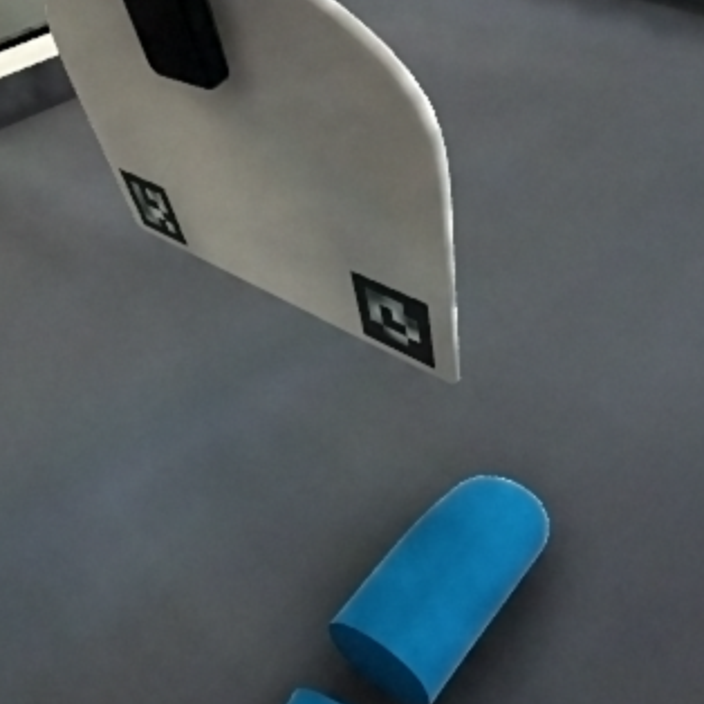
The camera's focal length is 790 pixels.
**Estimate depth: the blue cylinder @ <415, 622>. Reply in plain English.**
The depth at the blue cylinder @ <415, 622> is 17.2 cm.

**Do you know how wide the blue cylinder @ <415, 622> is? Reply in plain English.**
From the image, the width of the blue cylinder @ <415, 622> is estimated at 2.7 cm.

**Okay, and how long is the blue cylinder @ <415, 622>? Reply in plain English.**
The longest visible dimension of the blue cylinder @ <415, 622> is 5.9 cm.

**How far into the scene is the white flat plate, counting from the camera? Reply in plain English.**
The distance from the camera to the white flat plate is 16.3 cm.

